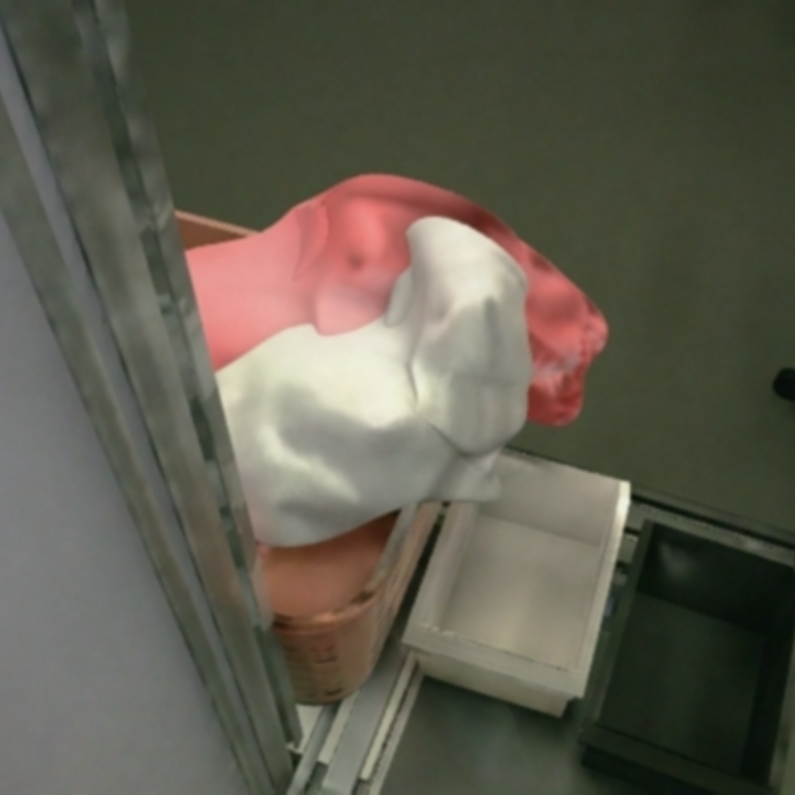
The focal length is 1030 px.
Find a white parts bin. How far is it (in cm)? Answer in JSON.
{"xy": [525, 581], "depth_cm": 74.0}
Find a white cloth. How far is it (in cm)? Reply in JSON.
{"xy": [352, 410], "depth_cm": 56.8}
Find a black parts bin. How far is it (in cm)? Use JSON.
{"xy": [718, 684], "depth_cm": 69.4}
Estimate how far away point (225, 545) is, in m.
0.434
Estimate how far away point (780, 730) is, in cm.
59.6
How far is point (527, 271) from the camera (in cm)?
65.1
